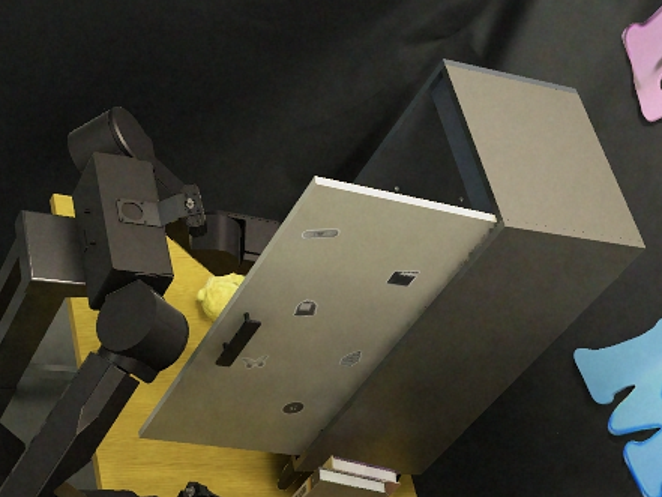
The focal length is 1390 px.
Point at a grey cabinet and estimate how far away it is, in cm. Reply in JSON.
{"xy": [470, 176], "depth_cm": 249.0}
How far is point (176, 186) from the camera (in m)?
2.638
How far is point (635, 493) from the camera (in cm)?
311.1
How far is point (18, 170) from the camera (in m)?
3.631
